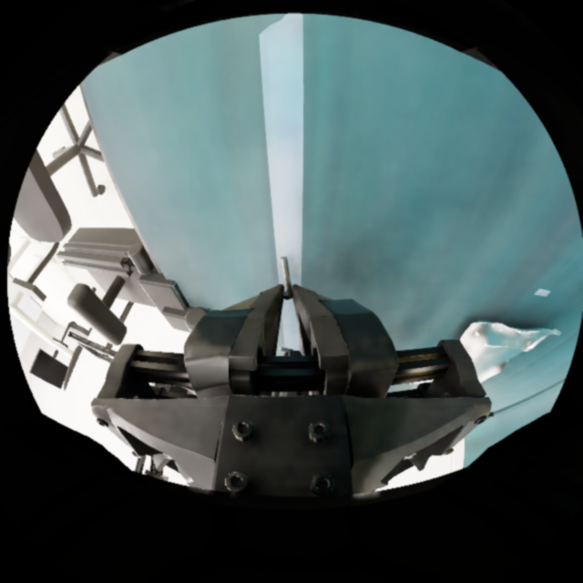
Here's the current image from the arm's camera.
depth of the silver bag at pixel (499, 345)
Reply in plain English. 16.5 cm, roughly.
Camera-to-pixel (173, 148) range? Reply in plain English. Estimated at 10.6 cm.
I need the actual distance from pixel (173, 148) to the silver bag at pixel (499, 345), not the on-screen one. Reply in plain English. Close to 28.5 cm.
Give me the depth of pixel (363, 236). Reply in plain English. Close to 13.5 cm.
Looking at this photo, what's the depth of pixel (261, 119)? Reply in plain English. Approximately 9.1 cm.
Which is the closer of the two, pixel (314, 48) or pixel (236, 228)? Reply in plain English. Closer: pixel (314, 48)
